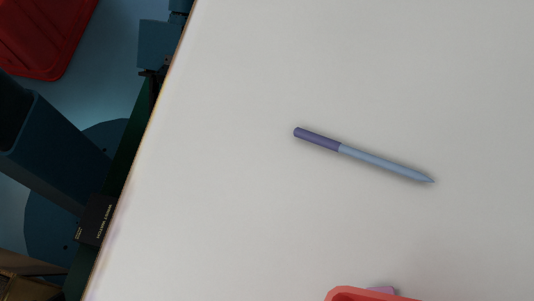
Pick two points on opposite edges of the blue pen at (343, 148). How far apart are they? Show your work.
Physical size ≈ 14.3 cm
Edges: (293, 130), (434, 182)
Size in pixels = √((434 − 293)² + (182 − 130)²) = 150 px
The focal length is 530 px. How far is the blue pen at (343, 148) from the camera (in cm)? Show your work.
Distance from the camera = focal length × physical size / size in pixels = 530 × 14.3 / 150 = 50.5 cm
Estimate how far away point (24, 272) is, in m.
0.972
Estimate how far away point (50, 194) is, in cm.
124.5
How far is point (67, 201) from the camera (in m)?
1.281
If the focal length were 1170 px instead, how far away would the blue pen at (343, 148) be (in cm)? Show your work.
Distance from the camera = focal length × physical size / size in pixels = 1170 × 14.3 / 150 = 111.5 cm
